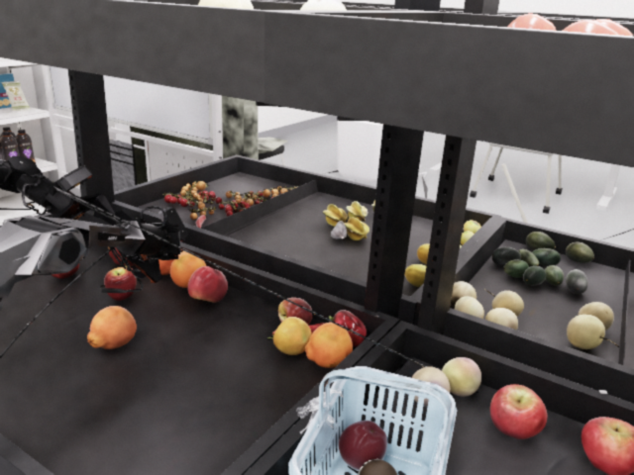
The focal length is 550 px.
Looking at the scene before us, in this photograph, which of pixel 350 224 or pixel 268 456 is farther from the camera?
pixel 350 224

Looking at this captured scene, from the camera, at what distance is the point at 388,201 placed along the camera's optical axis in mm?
1186

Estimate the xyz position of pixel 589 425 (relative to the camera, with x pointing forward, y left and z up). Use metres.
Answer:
(0.962, -0.476, -0.328)

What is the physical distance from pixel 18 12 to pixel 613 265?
1.705 meters

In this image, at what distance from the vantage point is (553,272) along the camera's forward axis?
157.0 centimetres

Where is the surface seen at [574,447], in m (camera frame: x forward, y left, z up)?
(1.013, -0.472, -0.387)

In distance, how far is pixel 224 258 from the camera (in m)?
1.523

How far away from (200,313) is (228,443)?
1.511ft

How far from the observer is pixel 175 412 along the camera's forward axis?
3.429ft

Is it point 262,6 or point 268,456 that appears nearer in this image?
point 268,456

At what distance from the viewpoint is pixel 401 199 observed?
121.5 centimetres

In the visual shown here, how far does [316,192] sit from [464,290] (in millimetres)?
993

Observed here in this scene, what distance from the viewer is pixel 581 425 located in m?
1.071

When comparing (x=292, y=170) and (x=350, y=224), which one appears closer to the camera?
(x=350, y=224)

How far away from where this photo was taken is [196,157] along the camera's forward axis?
2.468m

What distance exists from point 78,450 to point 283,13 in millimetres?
794

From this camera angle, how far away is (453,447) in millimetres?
997
